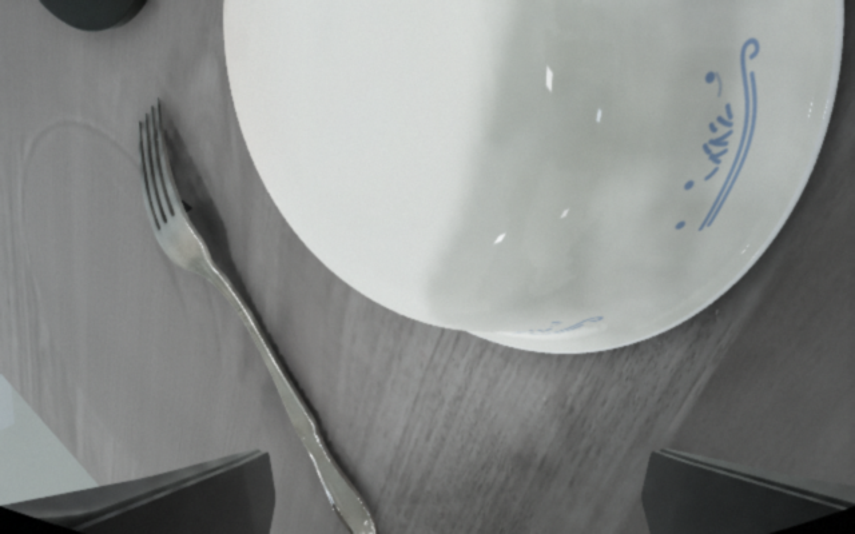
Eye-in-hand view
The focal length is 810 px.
Q1. left/right distance from the fingertips to the silver fork at (167,222)
A1. Best guess: 98 mm to the left.

Q2. left/right distance from the fingertips to point (506,471)
A2. Best guess: 19 mm to the right.

Q3. left/right distance from the fingertips to point (225,192)
A3. Best guess: 78 mm to the left.

